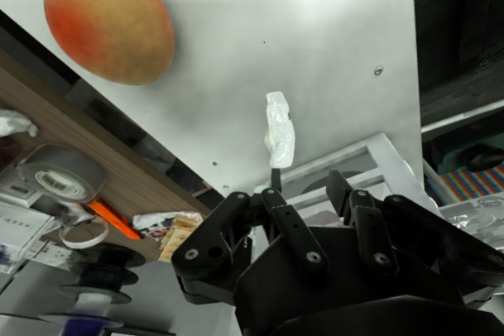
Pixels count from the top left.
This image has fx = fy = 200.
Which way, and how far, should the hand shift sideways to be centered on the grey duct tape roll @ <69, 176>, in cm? Close to 38.8 centimeters left.
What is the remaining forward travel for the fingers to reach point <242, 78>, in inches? Close to 3.4 inches.
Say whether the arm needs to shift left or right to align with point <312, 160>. My answer: right.
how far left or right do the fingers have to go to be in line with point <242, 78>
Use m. My estimate is 0.057 meters left.
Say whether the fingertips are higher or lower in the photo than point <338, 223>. The fingertips are higher in the photo.
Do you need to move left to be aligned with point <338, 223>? no
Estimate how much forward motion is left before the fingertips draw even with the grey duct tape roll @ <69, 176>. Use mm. Still 163 millimeters.
